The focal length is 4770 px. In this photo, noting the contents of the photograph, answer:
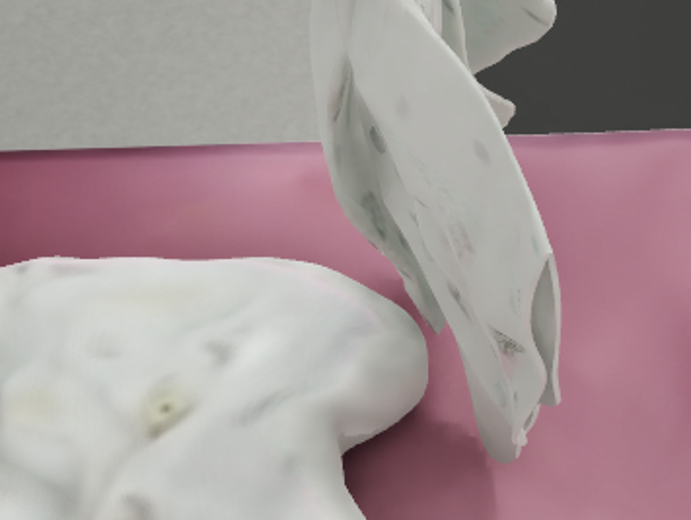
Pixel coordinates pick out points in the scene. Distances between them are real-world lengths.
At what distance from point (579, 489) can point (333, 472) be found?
0.086 m

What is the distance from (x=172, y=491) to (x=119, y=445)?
2.6cm

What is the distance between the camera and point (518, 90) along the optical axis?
2.585 metres

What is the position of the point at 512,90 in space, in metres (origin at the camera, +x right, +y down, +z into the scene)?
(0.091, -0.092, 2.585)

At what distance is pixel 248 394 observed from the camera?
1523 mm

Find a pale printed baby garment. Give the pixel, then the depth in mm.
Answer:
(392,76), 1385 mm

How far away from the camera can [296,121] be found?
2238 millimetres

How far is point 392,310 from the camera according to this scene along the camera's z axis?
61.32 inches

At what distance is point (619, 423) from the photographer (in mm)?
1563

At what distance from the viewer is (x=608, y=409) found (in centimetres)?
156.7

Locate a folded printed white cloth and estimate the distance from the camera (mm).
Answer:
(203, 503), 1506 mm

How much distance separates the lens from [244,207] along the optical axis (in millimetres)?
1626

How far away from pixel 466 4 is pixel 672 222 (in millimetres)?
159

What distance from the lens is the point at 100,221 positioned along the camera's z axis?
1.624 metres

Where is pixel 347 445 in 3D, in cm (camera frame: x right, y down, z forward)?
(0.1, 6.0, 155.2)

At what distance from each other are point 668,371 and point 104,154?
0.214 m
